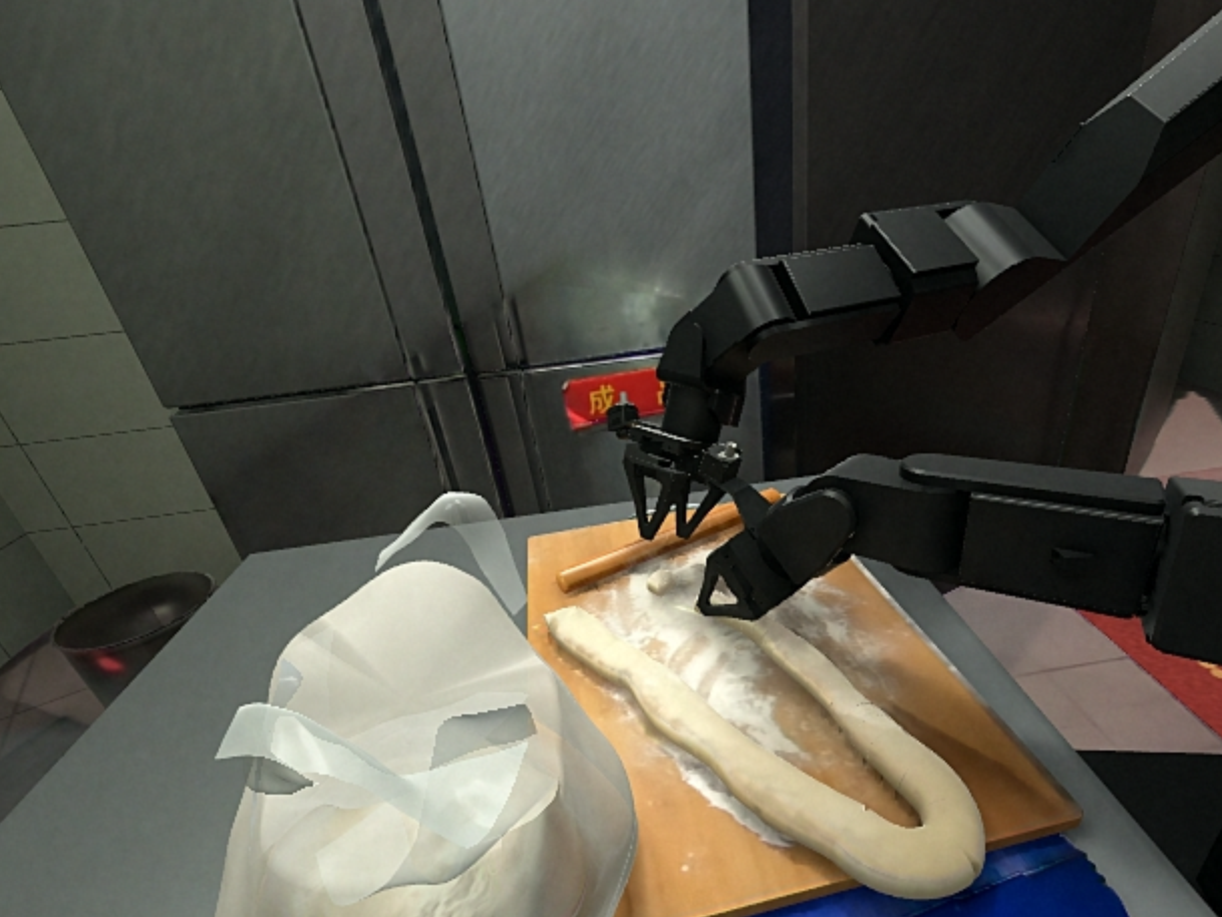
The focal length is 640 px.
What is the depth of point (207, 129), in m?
1.068
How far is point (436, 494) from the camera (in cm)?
142.9
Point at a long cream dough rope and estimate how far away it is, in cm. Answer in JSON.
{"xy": [787, 809], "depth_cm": 38.8}
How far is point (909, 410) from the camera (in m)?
1.534
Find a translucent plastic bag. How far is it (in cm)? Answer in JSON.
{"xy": [374, 863], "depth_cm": 24.0}
